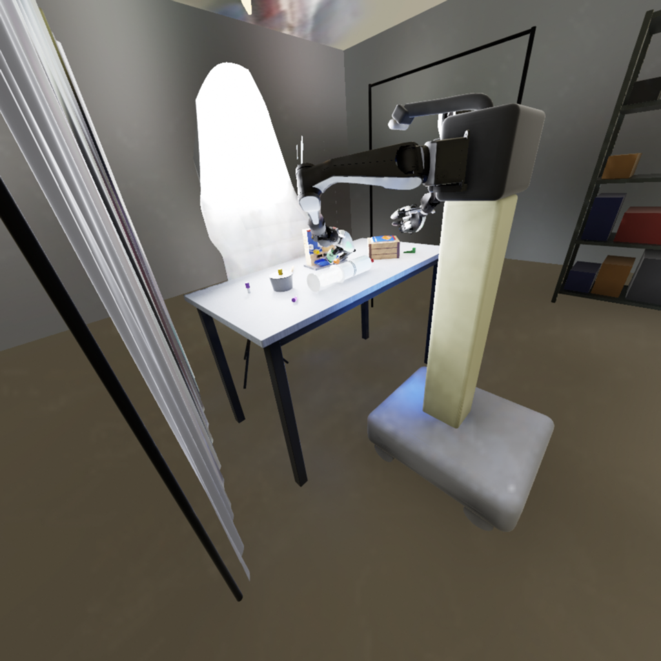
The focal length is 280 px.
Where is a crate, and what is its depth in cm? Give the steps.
Pixel: (386, 250)
Edge pixels: (367, 248), (399, 246)
Size in the image = sqrt((399 - 367)**2 + (248 - 246)**2) = 32 px
True size ~ 15.6 cm
Distance from the camera = focal length * true size / size in the image = 280 * 15.6 / 32 = 136.5 cm
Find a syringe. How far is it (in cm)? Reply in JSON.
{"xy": [345, 272], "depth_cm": 110.9}
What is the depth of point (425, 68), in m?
1.619
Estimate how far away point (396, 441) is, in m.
1.119
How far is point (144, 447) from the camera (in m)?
0.518
